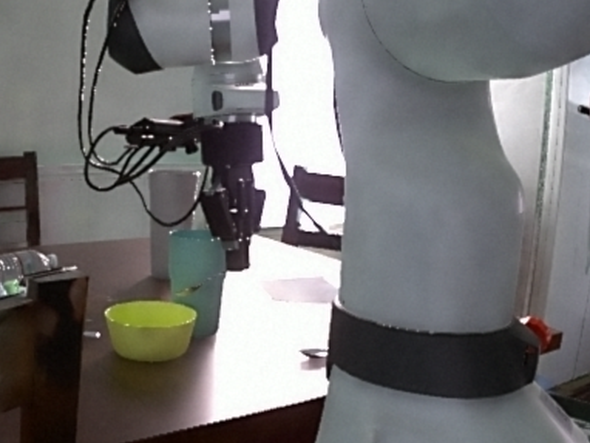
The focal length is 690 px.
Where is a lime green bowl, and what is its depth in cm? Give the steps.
Pixel: (153, 334)
Opposite edges: (110, 331), (193, 331)
Size in the image = 193 − 110 = 83 px
Physical size ≈ 10.6 cm
Distance from the camera = focal length × physical size ÷ size in the image = 690 × 10.6 ÷ 83 = 88.1 cm
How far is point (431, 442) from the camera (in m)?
0.367
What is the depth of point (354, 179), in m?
0.379
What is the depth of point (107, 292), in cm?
117.7
